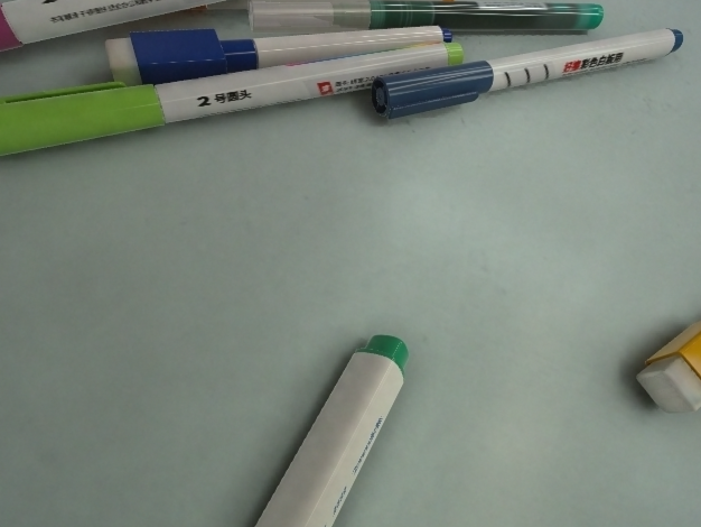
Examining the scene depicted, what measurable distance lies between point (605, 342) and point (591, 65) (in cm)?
10.7

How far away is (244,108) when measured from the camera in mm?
129

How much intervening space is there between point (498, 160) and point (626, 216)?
4.5 cm

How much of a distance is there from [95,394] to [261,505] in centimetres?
4.1

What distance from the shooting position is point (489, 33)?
17.4cm

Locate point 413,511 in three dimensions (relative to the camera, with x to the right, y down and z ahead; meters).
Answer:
(0.013, 0.053, 0.095)

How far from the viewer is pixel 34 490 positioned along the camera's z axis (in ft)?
0.27

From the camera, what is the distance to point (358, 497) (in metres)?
0.09

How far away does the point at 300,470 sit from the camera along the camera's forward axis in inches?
3.40

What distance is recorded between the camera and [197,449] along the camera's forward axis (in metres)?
0.09

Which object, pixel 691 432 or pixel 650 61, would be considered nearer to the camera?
pixel 691 432

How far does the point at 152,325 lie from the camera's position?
101 mm

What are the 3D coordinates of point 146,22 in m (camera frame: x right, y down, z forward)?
(-0.066, -0.077, 0.142)

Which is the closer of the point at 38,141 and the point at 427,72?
the point at 38,141

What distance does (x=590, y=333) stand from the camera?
4.82 inches

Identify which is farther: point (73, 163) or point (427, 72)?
point (427, 72)

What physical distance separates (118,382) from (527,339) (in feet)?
0.33

